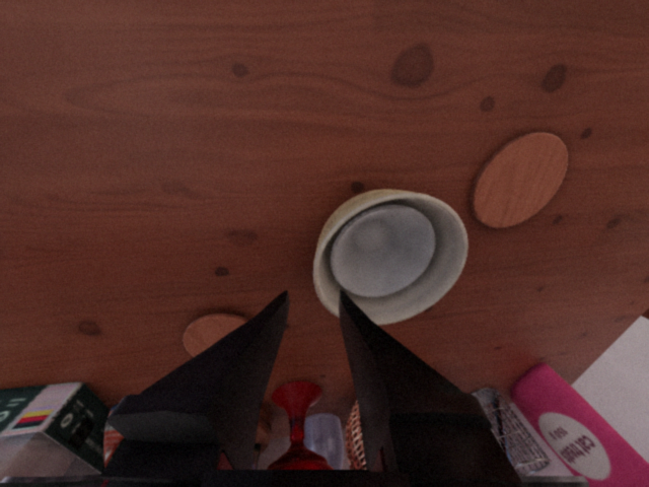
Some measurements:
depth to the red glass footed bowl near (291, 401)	31.3 centimetres
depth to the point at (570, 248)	25.1 centimetres
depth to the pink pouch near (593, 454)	30.4 centimetres
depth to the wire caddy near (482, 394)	40.5 centimetres
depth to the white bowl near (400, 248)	20.1 centimetres
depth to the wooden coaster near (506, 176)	19.1 centimetres
